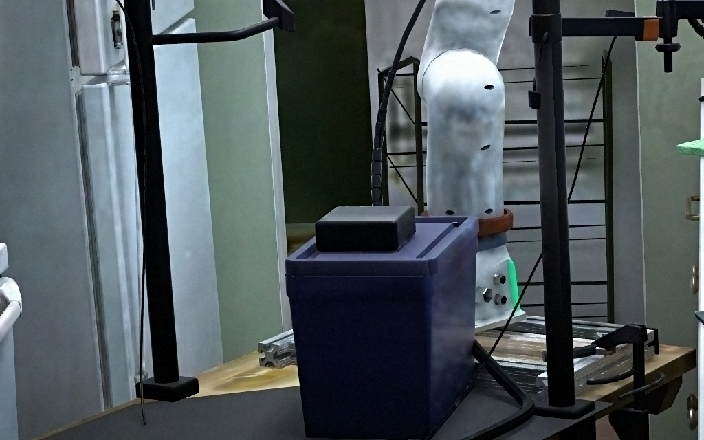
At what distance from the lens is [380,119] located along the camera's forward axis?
3.556m

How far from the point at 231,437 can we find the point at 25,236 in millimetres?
884

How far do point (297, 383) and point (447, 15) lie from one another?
1.843ft

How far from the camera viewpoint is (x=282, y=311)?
4814 mm

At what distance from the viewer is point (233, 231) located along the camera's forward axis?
4.791 meters

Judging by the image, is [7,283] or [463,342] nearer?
[463,342]

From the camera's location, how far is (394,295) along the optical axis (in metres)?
3.068

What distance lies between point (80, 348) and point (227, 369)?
505 millimetres

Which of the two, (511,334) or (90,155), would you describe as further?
(90,155)

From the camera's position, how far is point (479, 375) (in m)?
3.368

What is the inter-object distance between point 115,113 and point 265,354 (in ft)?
1.785

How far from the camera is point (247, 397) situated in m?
3.376

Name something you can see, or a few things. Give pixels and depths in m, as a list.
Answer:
- dark blue storage container (438, 251): 3.105 m
- black box (354, 233): 3.144 m

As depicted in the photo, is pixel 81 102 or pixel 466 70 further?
pixel 81 102

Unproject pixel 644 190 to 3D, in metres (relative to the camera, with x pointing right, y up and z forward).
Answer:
(0.561, 0.057, 4.667)

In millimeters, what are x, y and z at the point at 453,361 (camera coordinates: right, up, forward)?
(134, -188, 3217)

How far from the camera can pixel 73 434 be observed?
3233 millimetres

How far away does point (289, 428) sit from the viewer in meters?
3.201
